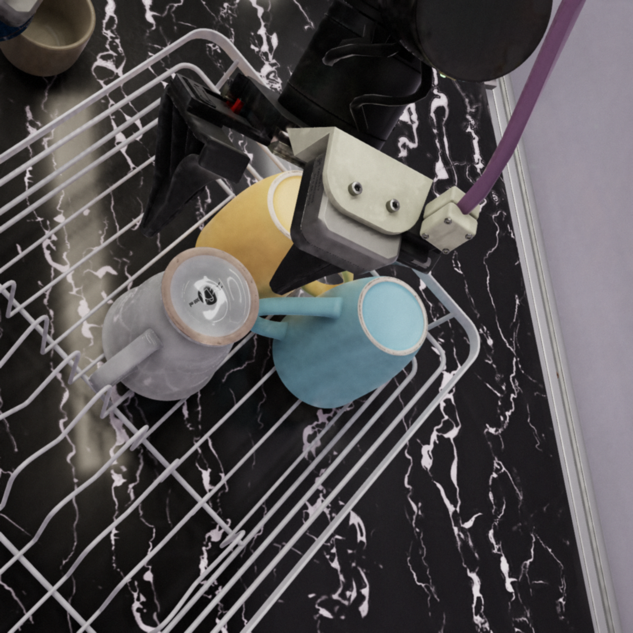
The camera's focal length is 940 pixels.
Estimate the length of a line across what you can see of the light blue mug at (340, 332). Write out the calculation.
Physical size ~ 8.6 cm
Opposite edges: (331, 288), (354, 400)
Size in pixels = sqrt((354 - 331)**2 + (400 - 288)**2) = 114 px
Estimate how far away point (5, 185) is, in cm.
67.7
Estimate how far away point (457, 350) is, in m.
0.819
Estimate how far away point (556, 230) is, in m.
0.936
